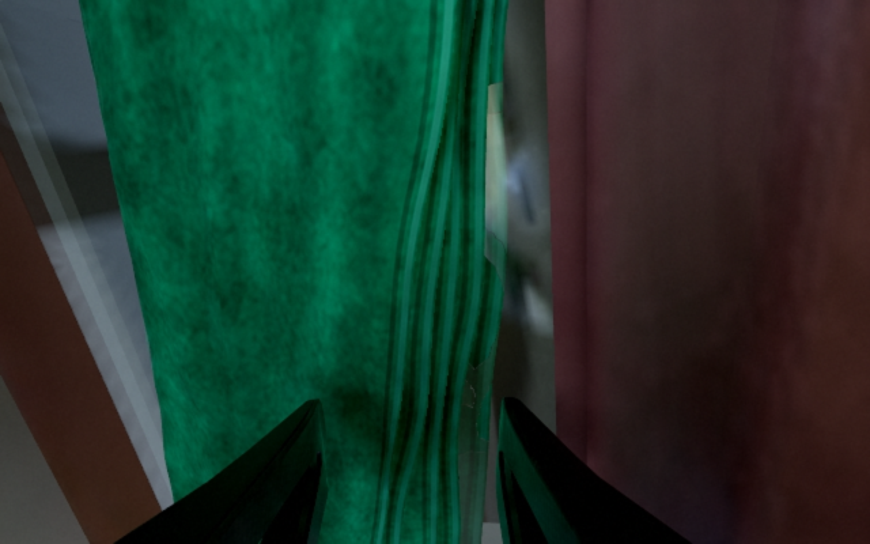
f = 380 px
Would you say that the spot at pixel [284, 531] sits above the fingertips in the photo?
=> no
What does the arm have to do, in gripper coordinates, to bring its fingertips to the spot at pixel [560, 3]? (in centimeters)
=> 3.2 right, then 9.1 up, then 1.9 forward
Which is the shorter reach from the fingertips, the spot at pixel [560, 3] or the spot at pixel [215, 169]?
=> spot at pixel [215, 169]
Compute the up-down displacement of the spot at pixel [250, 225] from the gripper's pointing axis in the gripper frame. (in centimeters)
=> 4.4 up
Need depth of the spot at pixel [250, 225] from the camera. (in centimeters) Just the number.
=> 9.8
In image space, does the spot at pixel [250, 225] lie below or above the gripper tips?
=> above
